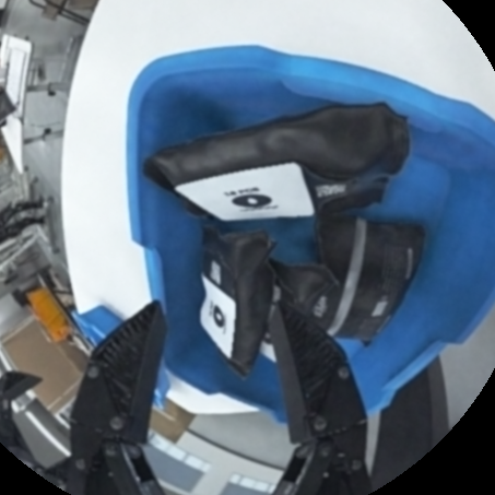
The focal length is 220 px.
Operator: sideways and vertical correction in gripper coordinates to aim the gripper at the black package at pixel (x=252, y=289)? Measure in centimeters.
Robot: 2.4 to the right and 1.5 down
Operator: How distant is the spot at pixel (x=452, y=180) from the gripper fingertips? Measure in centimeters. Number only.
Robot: 18.6
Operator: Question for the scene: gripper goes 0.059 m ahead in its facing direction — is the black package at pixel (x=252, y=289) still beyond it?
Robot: no
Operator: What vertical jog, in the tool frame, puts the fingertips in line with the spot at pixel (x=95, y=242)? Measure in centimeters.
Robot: 9.4 down
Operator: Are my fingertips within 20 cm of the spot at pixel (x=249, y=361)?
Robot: yes
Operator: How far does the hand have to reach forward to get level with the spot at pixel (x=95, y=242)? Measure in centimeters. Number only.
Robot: 20.4
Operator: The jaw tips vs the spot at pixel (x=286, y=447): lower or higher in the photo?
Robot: higher
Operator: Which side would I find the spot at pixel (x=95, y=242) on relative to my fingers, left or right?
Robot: left
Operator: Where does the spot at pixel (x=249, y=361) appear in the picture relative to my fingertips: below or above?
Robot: below
